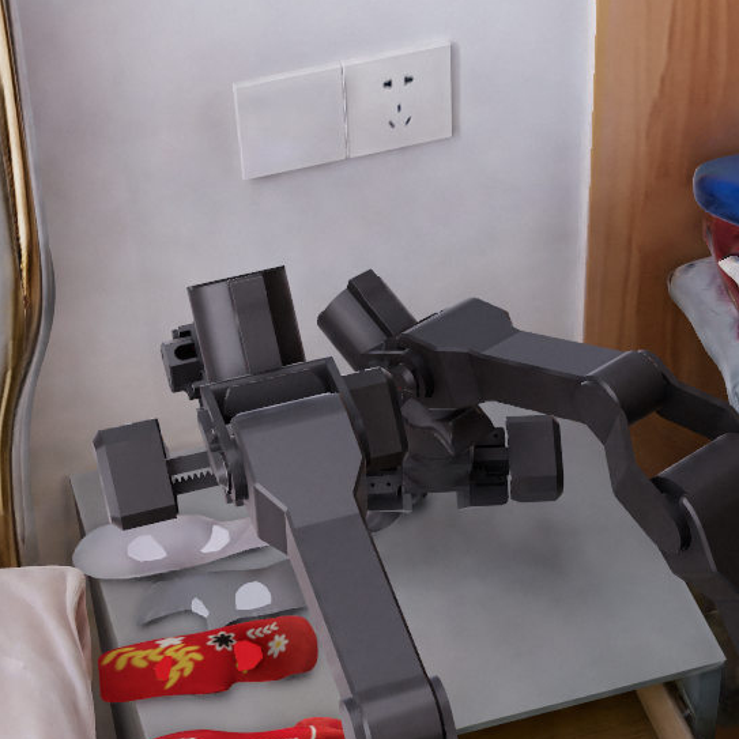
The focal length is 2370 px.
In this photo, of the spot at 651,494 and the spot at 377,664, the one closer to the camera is the spot at 377,664.
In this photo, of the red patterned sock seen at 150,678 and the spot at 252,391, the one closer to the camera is the spot at 252,391.
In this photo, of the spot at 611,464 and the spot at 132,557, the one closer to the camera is the spot at 611,464.
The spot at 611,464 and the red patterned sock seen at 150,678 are 0.47 m apart.
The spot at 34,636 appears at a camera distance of 1.63 m.
